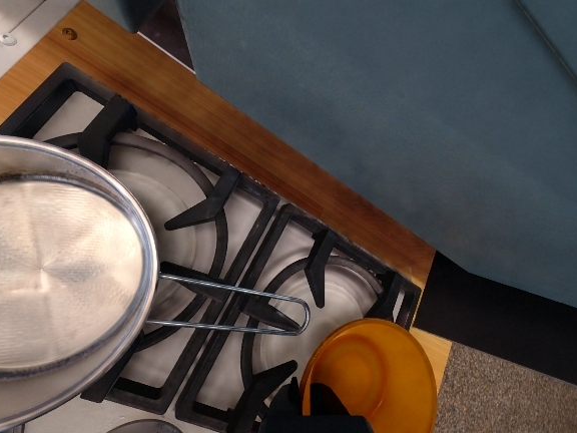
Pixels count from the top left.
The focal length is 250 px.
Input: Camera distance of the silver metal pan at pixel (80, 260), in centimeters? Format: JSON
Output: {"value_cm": 11.5}
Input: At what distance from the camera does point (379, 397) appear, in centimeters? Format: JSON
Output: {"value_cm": 14.9}
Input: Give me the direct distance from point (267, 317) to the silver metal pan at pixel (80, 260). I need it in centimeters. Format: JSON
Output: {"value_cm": 9.6}
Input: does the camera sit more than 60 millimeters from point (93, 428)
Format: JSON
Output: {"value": true}
